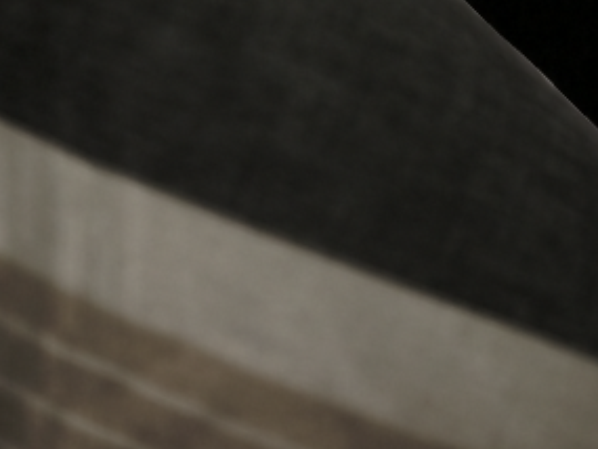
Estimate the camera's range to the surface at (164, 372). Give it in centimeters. The surface at (164, 372) sits about 12.7 cm away.
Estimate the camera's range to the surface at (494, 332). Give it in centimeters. The surface at (494, 332) sits about 12.9 cm away.
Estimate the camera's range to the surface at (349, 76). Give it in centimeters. The surface at (349, 76) sits about 12.4 cm away.
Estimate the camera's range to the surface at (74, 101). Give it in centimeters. The surface at (74, 101) sits about 12.2 cm away.
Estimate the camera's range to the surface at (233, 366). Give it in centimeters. The surface at (233, 366) sits about 12.6 cm away.
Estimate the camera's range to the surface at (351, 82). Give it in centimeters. The surface at (351, 82) sits about 12.4 cm away.
